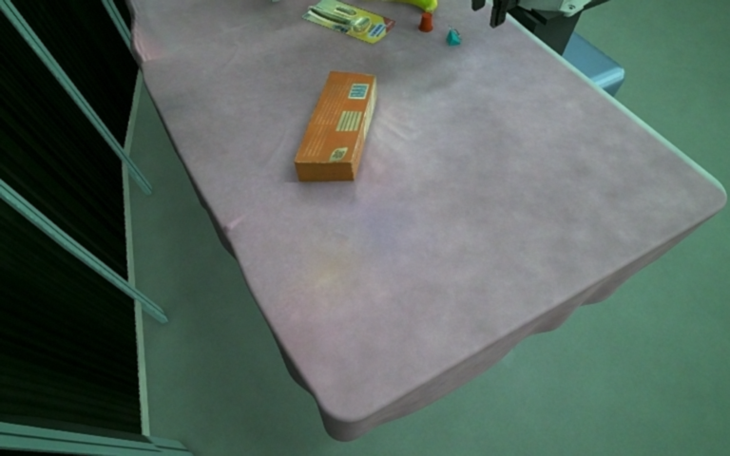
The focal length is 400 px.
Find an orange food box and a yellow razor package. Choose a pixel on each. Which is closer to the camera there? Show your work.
Orange food box: at (339, 148), depth ≈ 61.7 cm
Yellow razor package: at (373, 28), depth ≈ 85.8 cm
Depths: 61.7 < 85.8
Closer to the camera: orange food box
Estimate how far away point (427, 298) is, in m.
0.541
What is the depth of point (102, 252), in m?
1.054
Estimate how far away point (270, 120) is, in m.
0.722
